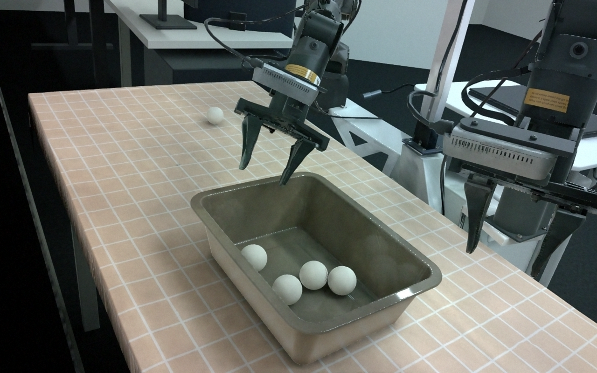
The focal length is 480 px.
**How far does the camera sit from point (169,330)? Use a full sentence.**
From the viewpoint of this photo, point (169,330) is 592 millimeters away.

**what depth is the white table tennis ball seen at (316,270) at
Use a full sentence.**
The estimated depth of the white table tennis ball seen at (316,270) from the camera is 665 millimeters.

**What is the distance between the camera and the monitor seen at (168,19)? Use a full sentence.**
Relative to the camera, the monitor seen at (168,19) sits at a depth of 1974 millimeters.

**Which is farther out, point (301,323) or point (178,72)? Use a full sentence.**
Measured from the camera, the farther of point (301,323) and point (178,72) is point (178,72).

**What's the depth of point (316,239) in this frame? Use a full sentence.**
In this image, the depth of point (316,239) is roughly 789 millimeters.

